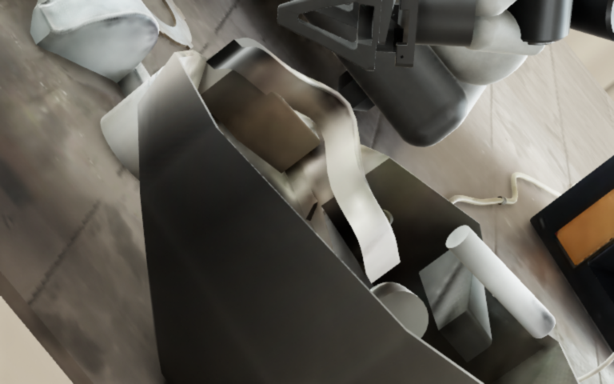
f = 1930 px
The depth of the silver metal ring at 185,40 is 4.9 feet.
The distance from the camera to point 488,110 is 8.1 feet.
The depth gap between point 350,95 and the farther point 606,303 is 1.3 feet.
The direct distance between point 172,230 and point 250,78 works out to 0.5 feet.
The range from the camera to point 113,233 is 3.6 feet.
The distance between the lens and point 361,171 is 3.6 feet.
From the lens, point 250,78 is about 3.6 feet away.
